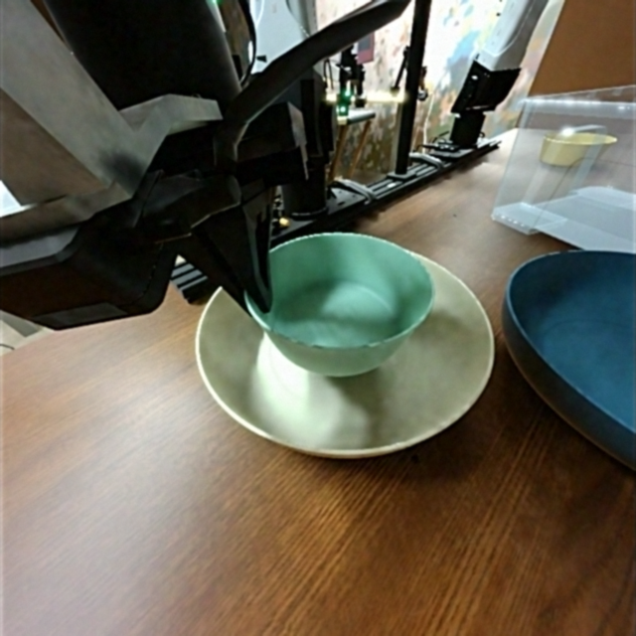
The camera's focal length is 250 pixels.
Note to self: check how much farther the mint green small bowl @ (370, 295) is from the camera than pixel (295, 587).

About 9.5 centimetres

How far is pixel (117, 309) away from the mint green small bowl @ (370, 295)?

About 17.5 centimetres

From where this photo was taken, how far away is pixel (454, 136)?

About 56.2 centimetres

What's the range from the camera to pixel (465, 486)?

About 13.9 centimetres

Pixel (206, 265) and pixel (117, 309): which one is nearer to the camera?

Pixel (117, 309)

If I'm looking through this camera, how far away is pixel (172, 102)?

About 6.8 centimetres

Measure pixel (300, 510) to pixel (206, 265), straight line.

About 14.3 centimetres

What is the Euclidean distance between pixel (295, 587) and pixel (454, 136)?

About 77.4 centimetres

